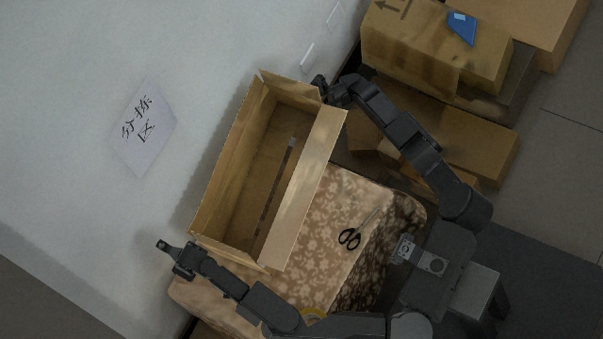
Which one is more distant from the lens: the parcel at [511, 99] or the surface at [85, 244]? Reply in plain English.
Farther: the parcel at [511, 99]
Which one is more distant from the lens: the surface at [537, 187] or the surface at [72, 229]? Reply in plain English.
Farther: the surface at [537, 187]
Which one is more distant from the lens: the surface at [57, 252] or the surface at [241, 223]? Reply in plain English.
Farther: the surface at [241, 223]
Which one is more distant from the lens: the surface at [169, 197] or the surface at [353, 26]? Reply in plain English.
Farther: the surface at [353, 26]
